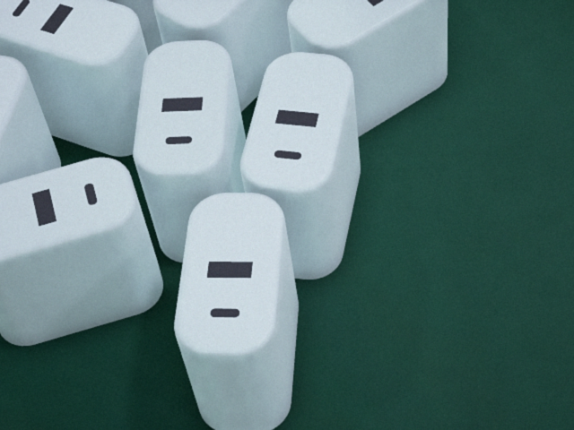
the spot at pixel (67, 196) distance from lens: 13 inches
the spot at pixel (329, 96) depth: 14 inches
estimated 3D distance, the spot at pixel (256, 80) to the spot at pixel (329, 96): 2 inches
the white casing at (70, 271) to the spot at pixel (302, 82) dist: 3 inches
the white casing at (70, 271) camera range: 13 inches
